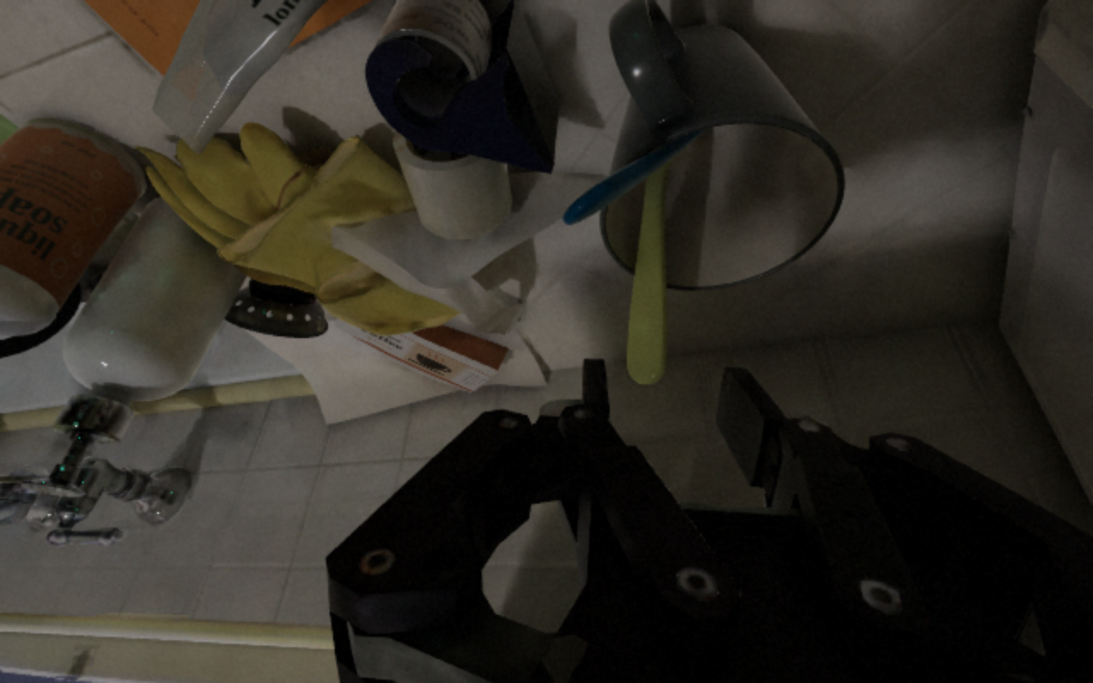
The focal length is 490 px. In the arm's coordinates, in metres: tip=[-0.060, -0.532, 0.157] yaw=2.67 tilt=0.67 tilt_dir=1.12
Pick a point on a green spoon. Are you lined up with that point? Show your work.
Green spoon: pixel (653, 335)
Where the gripper would land if lowered vertically: (634, 111)
Gap right in the picture ≈ 0.008 m
Gap up in the picture ≈ -0.038 m
Picture right, in the arm's axes = (cos(yaw), sin(yaw)) = (cos(2.67), sin(2.67)) = (-0.891, 0.454)
Picture up, in the arm's axes = (-sin(yaw), cos(yaw)) = (-0.454, -0.891)
Move = gap right × picture right + gap up × picture up = 0.008 × (-0.891, 0.454) + (-0.038) × (-0.454, -0.891) = (0.010, 0.037) m
Goal = tip + move = (-0.060, -0.532) + (0.010, 0.037) = (-0.050, -0.495) m
Distance to move = √(0.010² + 0.037²) = 0.038 m
Lined up (within 0.02 m)? 0.038 ≥ 0.02, so no
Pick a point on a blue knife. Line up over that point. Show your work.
Blue knife: pixel (639, 173)
Where the gripper would land if lowered vertically: (634, 111)
Gap right in the picture ≈ -0.010 m
Gap up in the picture ≈ 0.044 m (measured in the arm's xy plane; from this camera angle, the point appears below the landing spot)
Picture right, in the arm's axes = (cos(yaw), sin(yaw)) = (cos(2.67), sin(2.67)) = (-0.891, 0.454)
Picture up, in the arm's axes = (-sin(yaw), cos(yaw)) = (-0.454, -0.891)
Move = gap right × picture right + gap up × picture up = -0.010 × (-0.891, 0.454) + 0.044 × (-0.454, -0.891) = (-0.011, -0.044) m
Goal = tip + move = (-0.060, -0.532) + (-0.011, -0.044) = (-0.071, -0.576) m
Distance to move = √((-0.011)² + (-0.044)²) = 0.045 m
Lined up before the move (within 0.02 m)? 0.045 ≥ 0.02, so no
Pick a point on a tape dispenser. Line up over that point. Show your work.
Tape dispenser: pixel (426, 108)
Where the gripper would land if lowered vertically: (634, 111)
Gap right in the picture ≈ -0.106 m
Gap up in the picture ≈ 0.005 m
Picture right, in the arm's axes = (cos(yaw), sin(yaw)) = (cos(2.67), sin(2.67)) = (-0.891, 0.454)
Picture up, in the arm's axes = (-sin(yaw), cos(yaw)) = (-0.454, -0.891)
Move = gap right × picture right + gap up × picture up = -0.106 × (-0.891, 0.454) + 0.005 × (-0.454, -0.891) = (0.092, -0.053) m
Goal = tip + move = (-0.060, -0.532) + (0.092, -0.053) = (0.032, -0.585) m
Distance to move = √(0.092² + (-0.053)²) = 0.106 m
Lined up before the move (within 0.02 m)? 0.106 ≥ 0.02, so no
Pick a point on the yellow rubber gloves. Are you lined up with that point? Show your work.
Yellow rubber gloves: pixel (265, 233)
Where the gripper would land if lowered vertically: (634, 111)
Gap right in the picture ≈ -0.222 m
Gap up in the picture ≈ -0.073 m
Picture right, in the arm's axes = (cos(yaw), sin(yaw)) = (cos(2.67), sin(2.67)) = (-0.891, 0.454)
Picture up, in the arm's axes = (-sin(yaw), cos(yaw)) = (-0.454, -0.891)
Move = gap right × picture right + gap up × picture up = -0.222 × (-0.891, 0.454) + (-0.073) × (-0.454, -0.891) = (0.231, -0.036) m
Goal = tip + move = (-0.060, -0.532) + (0.231, -0.036) = (0.171, -0.568) m
Distance to move = √(0.231² + (-0.036)²) = 0.234 m
Lined up (within 0.02 m)? 0.234 ≥ 0.02, so no
